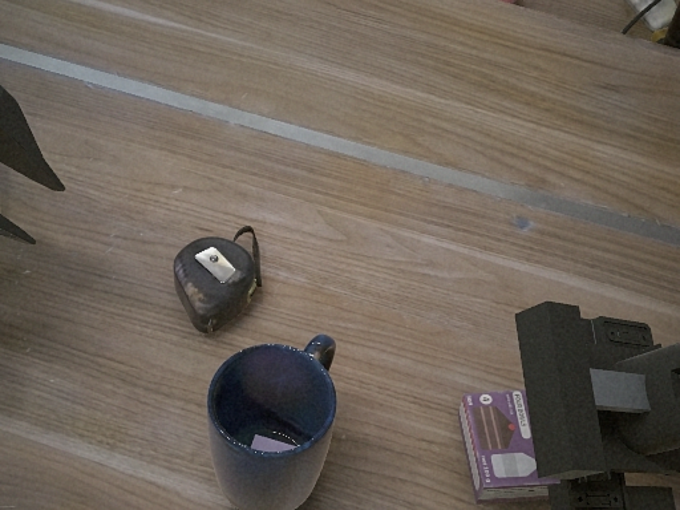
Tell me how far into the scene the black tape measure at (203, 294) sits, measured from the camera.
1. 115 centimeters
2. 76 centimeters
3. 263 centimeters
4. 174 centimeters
2
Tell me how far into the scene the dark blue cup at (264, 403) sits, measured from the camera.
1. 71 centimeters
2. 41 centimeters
1
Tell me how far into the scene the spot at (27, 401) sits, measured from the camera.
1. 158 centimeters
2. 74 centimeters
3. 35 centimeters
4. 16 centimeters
2
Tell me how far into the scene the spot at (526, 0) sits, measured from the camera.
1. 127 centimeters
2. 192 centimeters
1
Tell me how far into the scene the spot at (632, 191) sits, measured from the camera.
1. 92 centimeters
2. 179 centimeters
1
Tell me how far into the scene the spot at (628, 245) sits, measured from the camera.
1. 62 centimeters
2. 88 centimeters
2
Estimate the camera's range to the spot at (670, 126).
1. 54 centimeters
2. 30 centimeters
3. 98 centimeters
3
